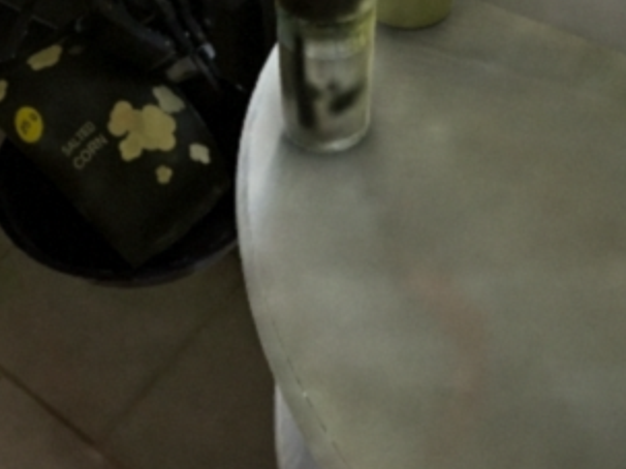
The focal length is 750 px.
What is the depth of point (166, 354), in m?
0.952
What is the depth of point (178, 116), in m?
0.515
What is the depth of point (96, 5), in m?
0.470
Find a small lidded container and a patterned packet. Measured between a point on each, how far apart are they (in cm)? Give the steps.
Small lidded container: at (319, 116), depth: about 34.3 cm
Patterned packet: at (124, 143), depth: about 49.3 cm
Offset across the image: about 13.1 cm
Depth offset = 49.3 - 34.3 = 15.0 cm
Straight-line distance = sqrt(offset across the image^2 + depth offset^2) = sqrt(13.1^2 + 15.0^2) = 19.9 cm
